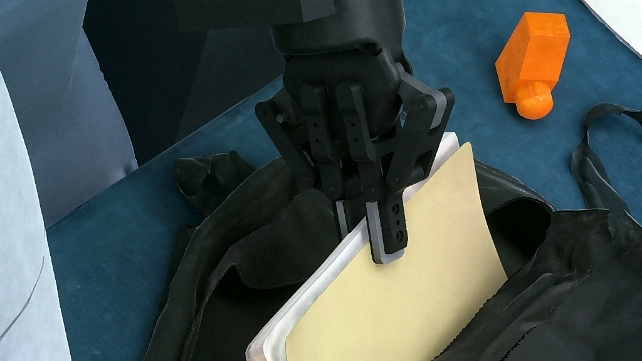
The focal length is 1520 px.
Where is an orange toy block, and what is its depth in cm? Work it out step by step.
Pixel: (527, 56)
Edge pixels: (517, 110), (541, 13)
Apparent span = sqrt((541 - 517)^2 + (110 - 13)^2) = 100 px
True span ≈ 7.3 cm
Distance = focal length * true span / apparent span = 1520 * 7.3 / 100 = 111.0 cm
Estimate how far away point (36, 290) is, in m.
0.40
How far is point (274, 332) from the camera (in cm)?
80.5
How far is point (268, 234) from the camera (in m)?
0.98
